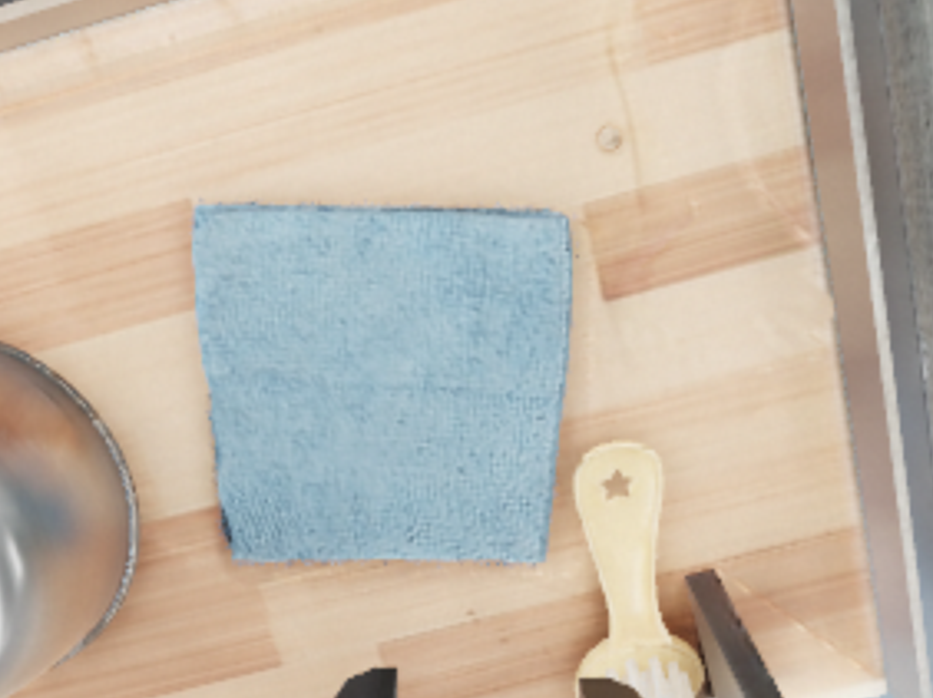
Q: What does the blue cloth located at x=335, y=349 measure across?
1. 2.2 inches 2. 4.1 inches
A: 2. 4.1 inches
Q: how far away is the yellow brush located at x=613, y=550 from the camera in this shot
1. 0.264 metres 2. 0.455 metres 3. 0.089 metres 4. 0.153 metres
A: 1. 0.264 metres
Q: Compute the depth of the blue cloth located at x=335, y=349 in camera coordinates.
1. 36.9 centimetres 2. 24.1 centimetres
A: 2. 24.1 centimetres
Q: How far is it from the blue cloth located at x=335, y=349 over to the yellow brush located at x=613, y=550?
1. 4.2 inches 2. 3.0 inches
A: 1. 4.2 inches
